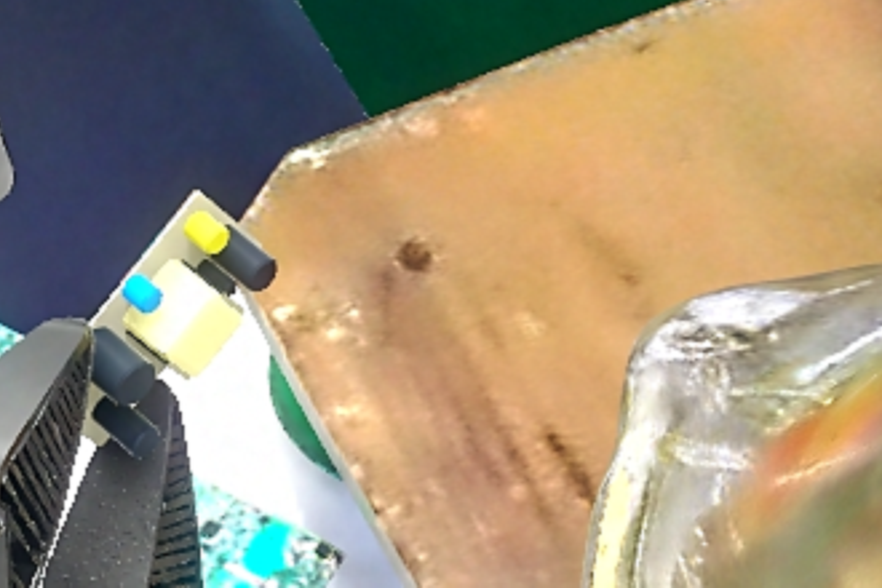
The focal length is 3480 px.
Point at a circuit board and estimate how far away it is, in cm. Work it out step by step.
Pixel: (175, 330)
Edges: (85, 437), (237, 221)
Size in pixels = sqrt((237 - 85)^2 + (437 - 221)^2) = 264 px
Real size: about 5.9 cm
Depth = focal length * real size / size in pixels = 3480 * 5.9 / 264 = 77.8 cm
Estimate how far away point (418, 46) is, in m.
1.126
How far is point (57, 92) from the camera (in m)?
1.102
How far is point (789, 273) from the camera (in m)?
0.968
